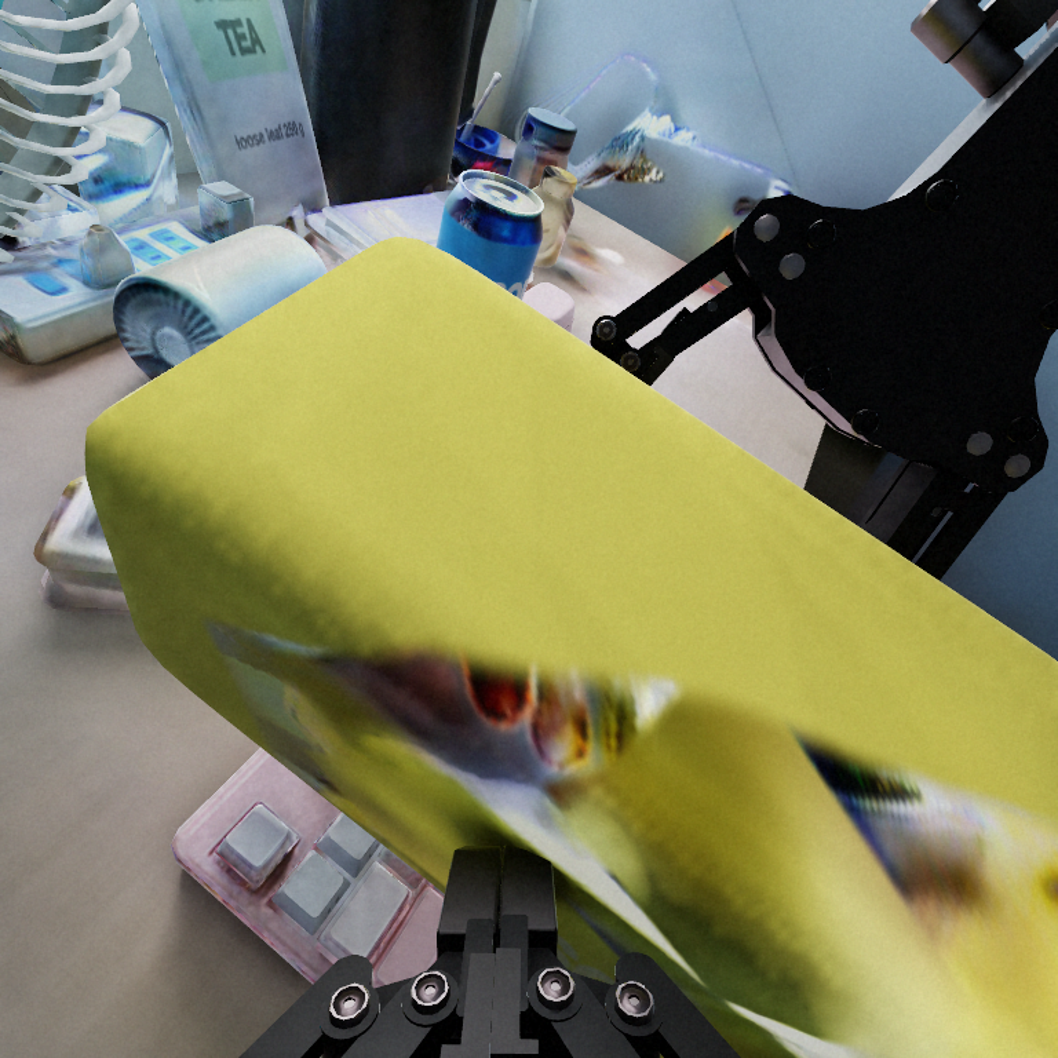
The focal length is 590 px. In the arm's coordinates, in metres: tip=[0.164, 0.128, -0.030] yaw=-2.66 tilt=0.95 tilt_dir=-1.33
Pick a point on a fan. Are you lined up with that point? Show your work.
Fan: pixel (14, 203)
Spot straight below the gripper: (462, 892)
Offset right in the picture ≈ -0.151 m
Offset up in the picture ≈ 0.150 m
Picture right, in the arm's axes = (cos(yaw), sin(yaw)) = (cos(-2.66), sin(-2.66)) = (-0.886, -0.463)
Picture up, in the arm's axes = (-sin(yaw), cos(yaw)) = (0.463, -0.886)
Move = offset right × picture right + offset up × picture up = -0.151 × (-0.886, -0.463) + 0.150 × (0.463, -0.886) = (0.203, -0.063) m
Target = tip + move = (0.164, 0.128) + (0.203, -0.063) = (0.367, 0.065) m
Distance to move = √(0.203² + (-0.063)²) = 0.213 m
Lined up (within 0.02 m)? 0.213 ≥ 0.02, so no
